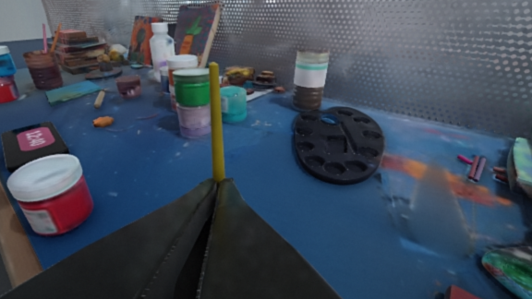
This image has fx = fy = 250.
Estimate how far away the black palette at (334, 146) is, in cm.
37.5
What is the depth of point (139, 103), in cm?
57.6
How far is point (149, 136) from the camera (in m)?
0.434
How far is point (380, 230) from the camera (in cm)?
25.0
